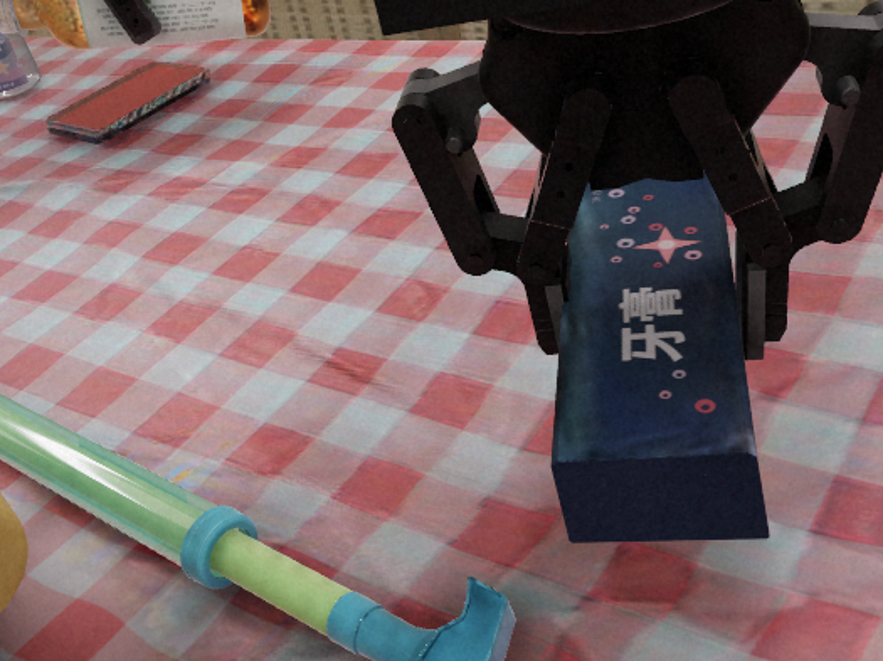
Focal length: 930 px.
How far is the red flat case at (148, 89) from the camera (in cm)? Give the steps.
Actual size ~ 12.9 cm
Edge pixels: (64, 136), (194, 65)
Size in the image = sqrt((194 - 64)**2 + (136 - 65)**2) = 148 px
Depth = focal length * actual size / size in the image = 930 * 12.9 / 148 = 81.1 cm
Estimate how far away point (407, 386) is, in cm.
43.7
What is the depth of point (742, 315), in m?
0.285
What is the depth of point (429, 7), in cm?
17.0
